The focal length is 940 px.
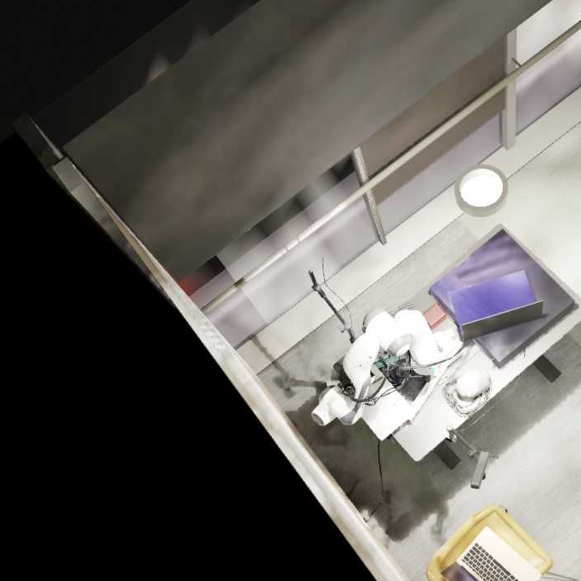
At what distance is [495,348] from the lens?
417.7 cm

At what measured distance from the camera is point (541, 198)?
5487 millimetres

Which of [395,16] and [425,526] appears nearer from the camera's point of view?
[395,16]

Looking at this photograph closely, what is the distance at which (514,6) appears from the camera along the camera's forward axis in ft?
13.89

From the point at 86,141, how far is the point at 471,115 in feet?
8.32

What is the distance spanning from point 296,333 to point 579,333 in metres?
1.58

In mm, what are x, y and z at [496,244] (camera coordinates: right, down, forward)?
(950, -210, 4344)

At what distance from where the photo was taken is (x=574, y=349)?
5128 mm

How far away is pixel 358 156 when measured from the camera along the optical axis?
461.7 centimetres

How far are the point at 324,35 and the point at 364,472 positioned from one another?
2520 mm

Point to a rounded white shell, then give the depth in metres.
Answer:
[465,388], 4.168 metres

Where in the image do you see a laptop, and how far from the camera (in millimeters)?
[483,578], 4094 millimeters

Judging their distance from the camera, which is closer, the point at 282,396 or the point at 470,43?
the point at 470,43

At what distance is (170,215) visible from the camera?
12.561 feet

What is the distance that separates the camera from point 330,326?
547.5 centimetres

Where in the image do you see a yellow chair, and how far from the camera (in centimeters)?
(513,536), 414.3 centimeters

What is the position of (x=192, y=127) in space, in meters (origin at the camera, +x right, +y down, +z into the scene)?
(-0.362, -0.606, 3.489)

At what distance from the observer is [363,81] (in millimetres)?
3944

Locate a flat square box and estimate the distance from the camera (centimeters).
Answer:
(558, 303), 418.7 centimeters

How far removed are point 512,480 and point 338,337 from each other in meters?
1.25

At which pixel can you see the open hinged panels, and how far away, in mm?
(515, 302), 4214 mm

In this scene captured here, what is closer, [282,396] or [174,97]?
[174,97]
